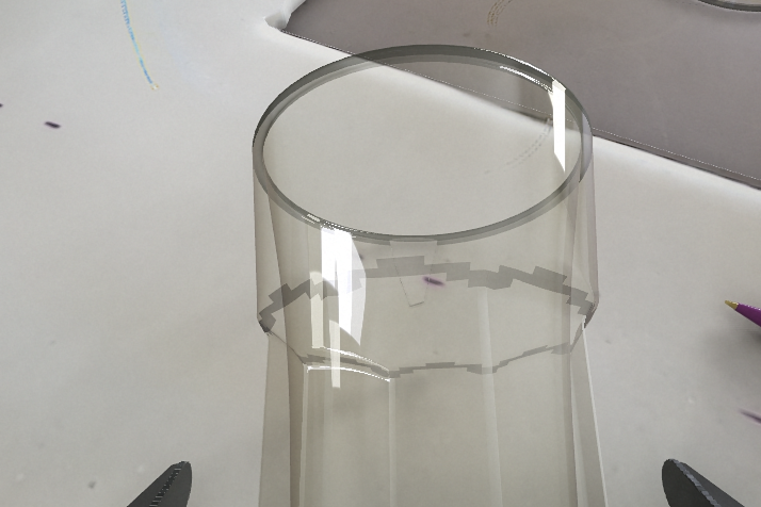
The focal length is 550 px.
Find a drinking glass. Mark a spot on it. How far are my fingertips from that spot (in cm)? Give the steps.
Where the fingertips would meet: pixel (425, 448), depth: about 10.6 cm
Drinking glass: pixel (452, 346), depth: about 9.1 cm
Forward = object depth - fingertip depth = 9.1 - 10.6 = -1.5 cm
Right of the fingertips: about 0.3 cm
Down from the fingertips: about -2.4 cm
Straight-line distance = sqrt(forward^2 + right^2 + down^2) = sqrt((-1.5)^2 + 0.3^2 + (-2.4)^2) = 2.8 cm
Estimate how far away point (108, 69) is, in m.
0.24
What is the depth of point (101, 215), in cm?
19.2
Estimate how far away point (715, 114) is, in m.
0.23
